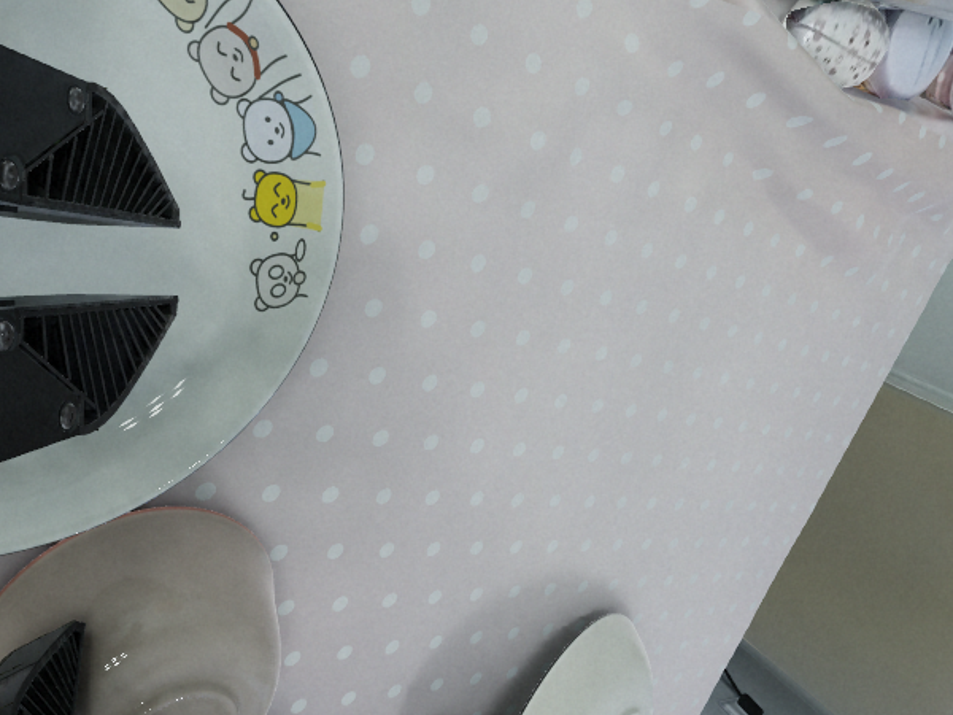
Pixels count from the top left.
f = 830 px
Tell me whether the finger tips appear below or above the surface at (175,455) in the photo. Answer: above
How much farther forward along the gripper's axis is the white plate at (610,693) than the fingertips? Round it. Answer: roughly 32 centimeters
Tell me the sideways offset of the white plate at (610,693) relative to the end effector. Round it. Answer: 14 centimeters right
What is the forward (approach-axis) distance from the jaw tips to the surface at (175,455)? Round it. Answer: roughly 9 centimeters
